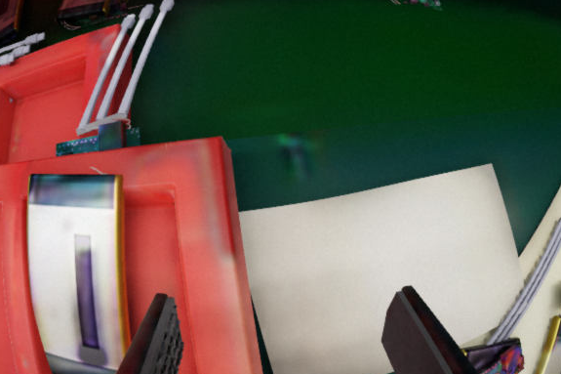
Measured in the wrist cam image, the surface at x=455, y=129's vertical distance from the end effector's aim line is 0.047m up.
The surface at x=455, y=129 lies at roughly 0.195m from the camera.
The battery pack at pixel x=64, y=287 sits 0.106m from the gripper's fingertips.
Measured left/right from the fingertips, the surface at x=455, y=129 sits 0.137m to the right.
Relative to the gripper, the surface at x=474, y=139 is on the right.
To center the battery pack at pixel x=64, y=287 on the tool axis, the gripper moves 0.101m to the left and 0.015m down.
